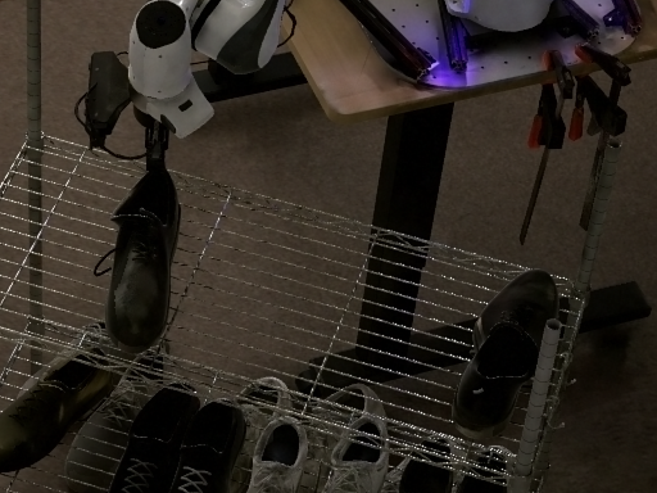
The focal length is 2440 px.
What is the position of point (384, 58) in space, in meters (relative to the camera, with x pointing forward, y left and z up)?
(3.764, -0.086, 0.289)

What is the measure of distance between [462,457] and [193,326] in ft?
2.032

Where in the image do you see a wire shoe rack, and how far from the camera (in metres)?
(521, 470), 3.448 metres

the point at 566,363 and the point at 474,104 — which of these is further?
the point at 474,104

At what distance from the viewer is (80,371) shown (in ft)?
13.293

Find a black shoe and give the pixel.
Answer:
[143,254]

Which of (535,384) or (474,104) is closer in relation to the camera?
(535,384)

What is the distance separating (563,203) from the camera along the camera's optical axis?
4.682m

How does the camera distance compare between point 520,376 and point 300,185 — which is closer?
point 520,376

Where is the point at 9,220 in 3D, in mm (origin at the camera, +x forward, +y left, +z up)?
(4535, 593, 49)

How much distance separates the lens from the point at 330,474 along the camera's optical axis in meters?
3.988

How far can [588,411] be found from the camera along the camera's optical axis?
14.182ft

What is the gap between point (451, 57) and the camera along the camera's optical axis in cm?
375.0

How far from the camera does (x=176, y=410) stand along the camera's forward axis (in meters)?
4.011

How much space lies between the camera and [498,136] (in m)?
4.797

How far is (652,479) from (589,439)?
13.2 centimetres

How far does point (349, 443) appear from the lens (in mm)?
3980

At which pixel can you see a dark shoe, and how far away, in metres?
[57,412], 3.933 metres

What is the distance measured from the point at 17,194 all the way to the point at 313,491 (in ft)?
2.972

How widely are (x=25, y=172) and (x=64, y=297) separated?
330mm
